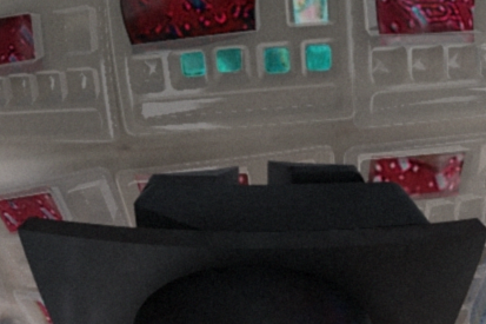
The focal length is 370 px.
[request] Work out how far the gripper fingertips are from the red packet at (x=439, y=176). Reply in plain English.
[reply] From the end effector fingertips to the red packet at (x=439, y=176) it is 15.1 cm.
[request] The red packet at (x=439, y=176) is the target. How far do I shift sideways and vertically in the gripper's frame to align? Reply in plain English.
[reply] To line the gripper up with the red packet at (x=439, y=176) in its own frame, it should move 13.4 cm to the right and 3.3 cm down.
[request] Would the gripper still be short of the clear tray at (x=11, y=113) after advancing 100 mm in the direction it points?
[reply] No.
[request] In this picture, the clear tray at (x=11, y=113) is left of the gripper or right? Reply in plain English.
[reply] In the photo, the clear tray at (x=11, y=113) is found to the left of the gripper.
